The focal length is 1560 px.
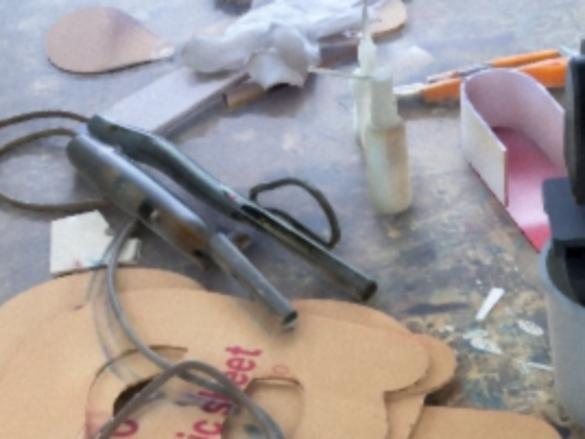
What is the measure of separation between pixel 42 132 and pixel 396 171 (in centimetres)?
33.3

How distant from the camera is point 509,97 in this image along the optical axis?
1283 millimetres

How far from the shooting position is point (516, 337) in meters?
1.087

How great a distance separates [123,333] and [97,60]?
0.415 metres

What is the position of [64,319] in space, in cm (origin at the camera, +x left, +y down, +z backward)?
(16.4, 7.3, -113.7)

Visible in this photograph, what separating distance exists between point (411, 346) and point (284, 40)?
1.347ft

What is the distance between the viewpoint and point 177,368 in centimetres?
104.4

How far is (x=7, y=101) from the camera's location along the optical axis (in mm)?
1423

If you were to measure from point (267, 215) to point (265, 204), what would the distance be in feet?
0.195

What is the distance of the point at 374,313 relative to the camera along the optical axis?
3.659 ft

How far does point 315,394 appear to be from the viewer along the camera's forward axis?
1.043 meters

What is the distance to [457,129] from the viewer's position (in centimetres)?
131.1

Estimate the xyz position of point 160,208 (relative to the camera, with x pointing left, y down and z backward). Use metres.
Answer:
(0.100, -0.008, -1.204)

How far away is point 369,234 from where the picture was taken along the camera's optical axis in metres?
1.204

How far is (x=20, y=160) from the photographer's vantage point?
1341mm

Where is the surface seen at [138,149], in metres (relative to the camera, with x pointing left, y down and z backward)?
(0.123, -0.056, -1.274)
